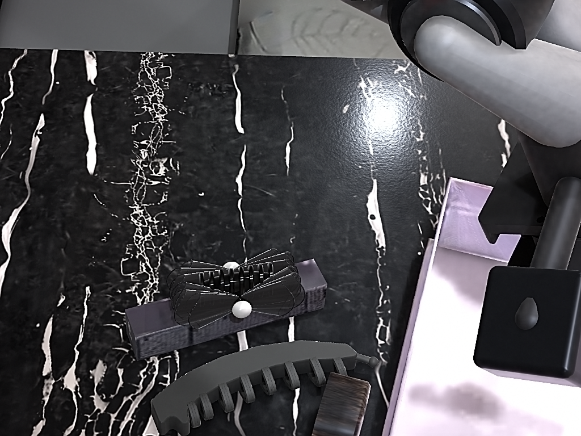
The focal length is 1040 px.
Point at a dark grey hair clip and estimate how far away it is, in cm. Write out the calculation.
Location: (202, 386)
Edge pixels: (151, 415), (347, 344)
Size in the image = √((347 - 151)² + (415 - 344)²) = 208 px
Actual size ≈ 11.4 cm
Depth = focal length · actual size / size in the image = 1040 · 11.4 / 208 = 57.0 cm
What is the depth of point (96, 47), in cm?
119.4
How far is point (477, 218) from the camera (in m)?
0.62
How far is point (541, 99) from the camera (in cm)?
40.1
